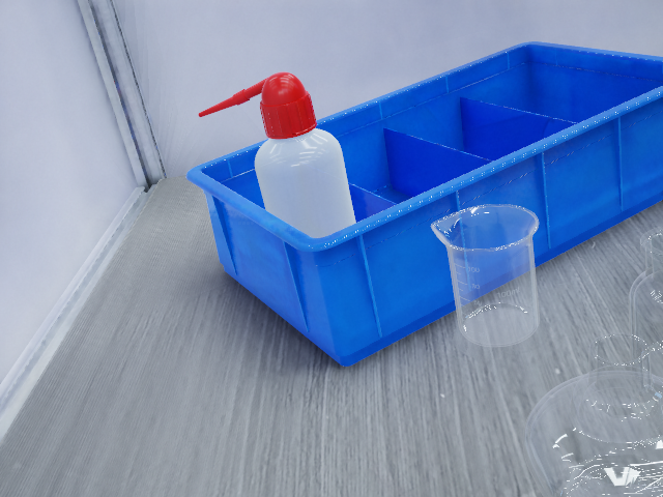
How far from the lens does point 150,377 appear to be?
510 mm

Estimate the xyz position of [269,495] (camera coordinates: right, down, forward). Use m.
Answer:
(-0.031, 0.124, 0.394)

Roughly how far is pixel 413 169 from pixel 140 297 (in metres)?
0.240

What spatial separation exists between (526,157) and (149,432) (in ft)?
0.922

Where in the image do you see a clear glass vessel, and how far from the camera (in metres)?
(493, 253), 0.429 metres

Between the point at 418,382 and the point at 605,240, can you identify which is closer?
the point at 418,382

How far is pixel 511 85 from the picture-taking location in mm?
716

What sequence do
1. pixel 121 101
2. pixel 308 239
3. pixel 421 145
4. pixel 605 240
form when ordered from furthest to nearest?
pixel 121 101
pixel 421 145
pixel 605 240
pixel 308 239

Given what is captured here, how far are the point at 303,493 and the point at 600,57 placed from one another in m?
0.443

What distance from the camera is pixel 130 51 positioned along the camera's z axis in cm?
83.8

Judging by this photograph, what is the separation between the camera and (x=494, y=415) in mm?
413

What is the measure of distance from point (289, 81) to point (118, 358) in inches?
8.68

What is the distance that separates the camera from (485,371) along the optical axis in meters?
0.448

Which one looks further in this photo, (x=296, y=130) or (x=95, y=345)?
(x=95, y=345)

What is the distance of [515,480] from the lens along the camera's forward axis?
37.1cm

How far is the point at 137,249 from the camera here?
2.281 feet

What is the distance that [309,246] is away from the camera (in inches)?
17.08

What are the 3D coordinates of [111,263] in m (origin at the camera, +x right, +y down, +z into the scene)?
(-0.190, 0.013, 0.679)
